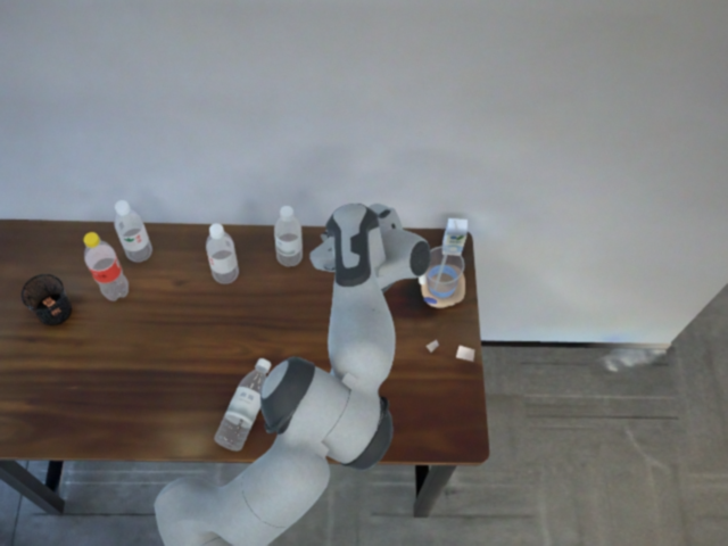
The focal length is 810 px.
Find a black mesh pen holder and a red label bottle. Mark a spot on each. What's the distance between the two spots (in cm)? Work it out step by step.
Black mesh pen holder: at (65, 308), depth ≈ 189.3 cm
Red label bottle: at (112, 271), depth ≈ 179.5 cm
Offset across the image ≈ 16.6 cm
Depth offset = 189.3 - 179.5 = 9.8 cm
Distance = √(offset across the image² + depth offset²) = √(16.6² + 9.8²) = 19.3 cm
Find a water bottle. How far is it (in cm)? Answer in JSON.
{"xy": [223, 270], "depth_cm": 188.2}
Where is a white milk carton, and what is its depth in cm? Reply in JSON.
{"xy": [452, 236], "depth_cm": 193.6}
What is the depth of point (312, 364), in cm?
122.0
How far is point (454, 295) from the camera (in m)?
1.950
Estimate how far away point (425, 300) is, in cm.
191.2
